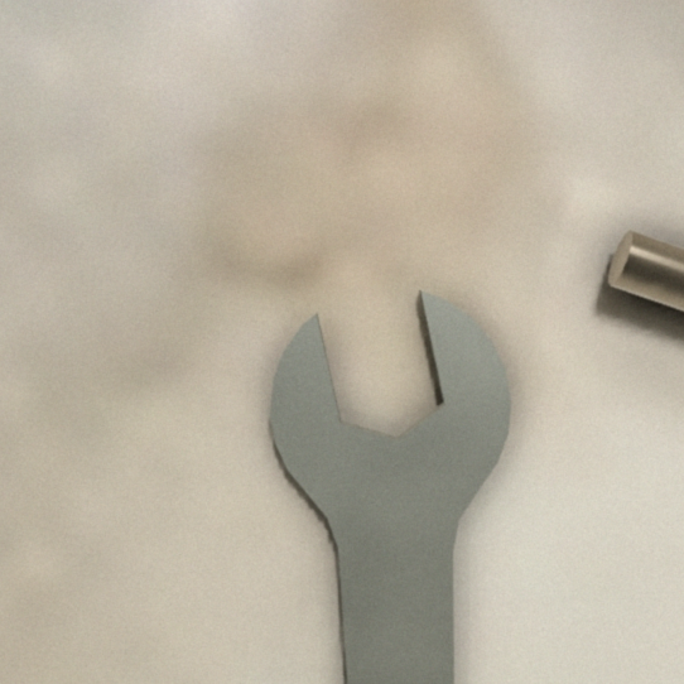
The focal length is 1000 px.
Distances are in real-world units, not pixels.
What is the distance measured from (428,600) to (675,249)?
44 millimetres

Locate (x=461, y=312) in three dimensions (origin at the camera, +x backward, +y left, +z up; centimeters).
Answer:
(-10.2, -1.2, 0.3)

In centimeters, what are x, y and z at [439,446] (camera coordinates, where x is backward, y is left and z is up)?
(-10.3, -1.0, -1.1)

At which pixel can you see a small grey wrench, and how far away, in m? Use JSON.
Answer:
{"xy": [379, 473], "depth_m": 0.104}

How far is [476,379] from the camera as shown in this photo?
0.337 ft

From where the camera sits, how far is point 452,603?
104 millimetres

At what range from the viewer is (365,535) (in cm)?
10.4

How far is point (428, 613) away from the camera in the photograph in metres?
0.10

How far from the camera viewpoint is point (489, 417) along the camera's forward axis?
0.10m

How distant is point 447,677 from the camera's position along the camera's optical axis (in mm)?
105

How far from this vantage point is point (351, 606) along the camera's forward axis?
105 mm

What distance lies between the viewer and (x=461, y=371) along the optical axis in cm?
10.3

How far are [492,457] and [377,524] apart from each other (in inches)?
0.54
